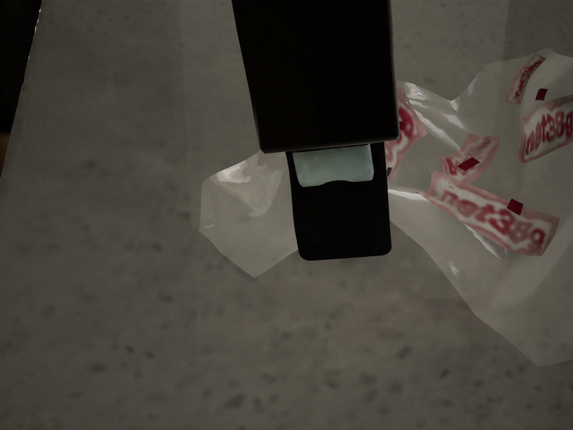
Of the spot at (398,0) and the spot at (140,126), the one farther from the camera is the spot at (398,0).
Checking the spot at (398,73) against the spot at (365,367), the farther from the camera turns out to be the spot at (398,73).
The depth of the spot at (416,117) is 30 cm.
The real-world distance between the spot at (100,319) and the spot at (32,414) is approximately 3 cm.
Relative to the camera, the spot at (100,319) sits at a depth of 29 cm.
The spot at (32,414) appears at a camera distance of 26 cm.
